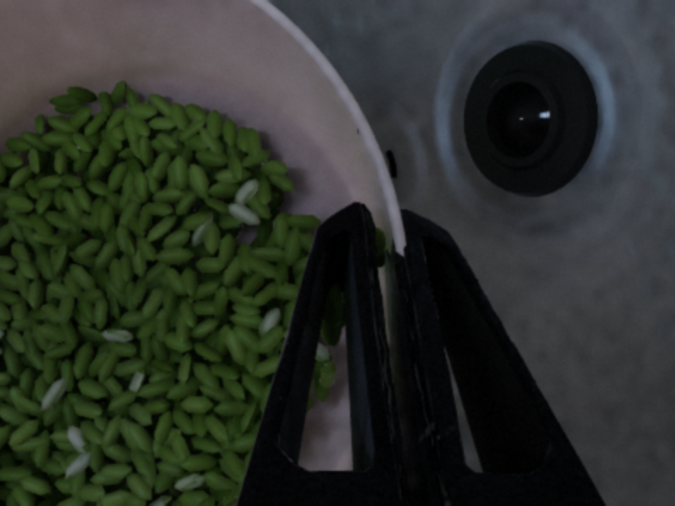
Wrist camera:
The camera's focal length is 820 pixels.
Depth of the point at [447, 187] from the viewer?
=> 8.1 inches
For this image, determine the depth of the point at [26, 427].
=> 6.2 inches
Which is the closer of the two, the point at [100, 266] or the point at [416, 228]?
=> The point at [416, 228]
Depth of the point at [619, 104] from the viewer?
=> 6.7 inches
